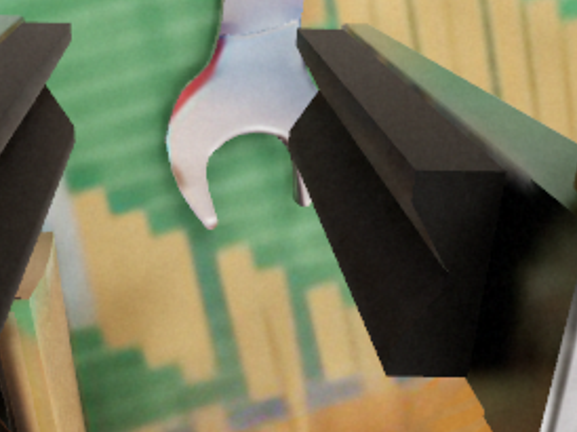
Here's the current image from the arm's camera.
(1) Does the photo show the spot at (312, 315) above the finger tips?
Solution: No.
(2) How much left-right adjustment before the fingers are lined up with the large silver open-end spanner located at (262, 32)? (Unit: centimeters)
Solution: 2.1 centimeters to the right.
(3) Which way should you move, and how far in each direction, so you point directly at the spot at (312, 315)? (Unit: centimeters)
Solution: 3.7 centimeters to the right; 8.3 centimeters down.
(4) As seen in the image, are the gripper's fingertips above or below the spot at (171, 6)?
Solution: Below.
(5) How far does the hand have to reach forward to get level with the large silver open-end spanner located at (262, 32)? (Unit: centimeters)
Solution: 7.6 centimeters.
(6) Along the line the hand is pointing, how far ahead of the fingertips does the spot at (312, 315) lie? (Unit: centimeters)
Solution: 6.6 centimeters.
